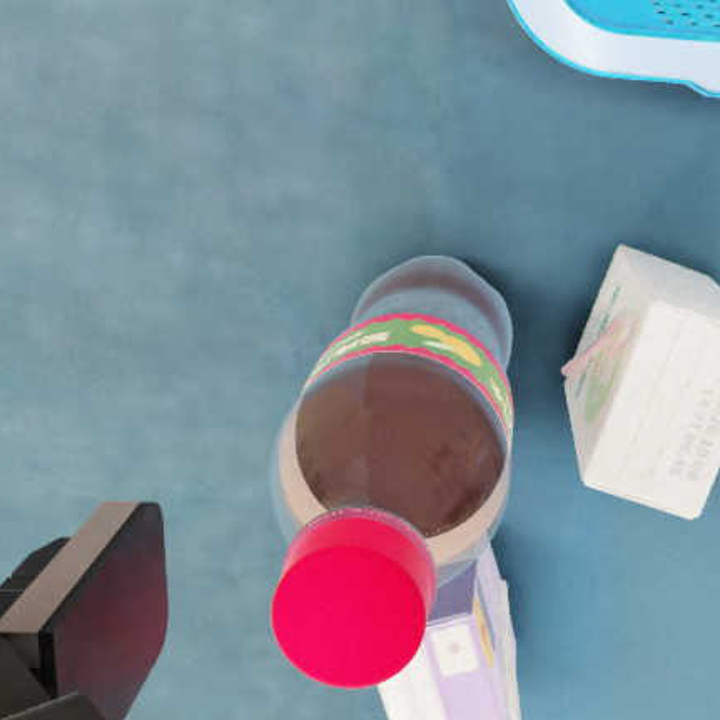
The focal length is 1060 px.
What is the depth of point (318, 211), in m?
0.431
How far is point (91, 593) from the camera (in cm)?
11.9
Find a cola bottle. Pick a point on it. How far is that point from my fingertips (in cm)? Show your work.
Where the fingertips would meet: pixel (472, 548), depth ≈ 15.3 cm
Cola bottle: pixel (410, 338), depth ≈ 29.3 cm
Ahead = object depth − fingertip depth = 29.3 − 15.3 = 14.0 cm
Right of the fingertips ≈ -1.8 cm
Down from the fingertips ≈ -2.5 cm
Distance = √(ahead² + right² + down²) = √(14.0² + (-1.8)² + (-2.5)²) = 14.3 cm
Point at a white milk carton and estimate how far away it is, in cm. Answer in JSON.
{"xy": [642, 348], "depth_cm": 32.9}
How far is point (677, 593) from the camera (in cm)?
46.1
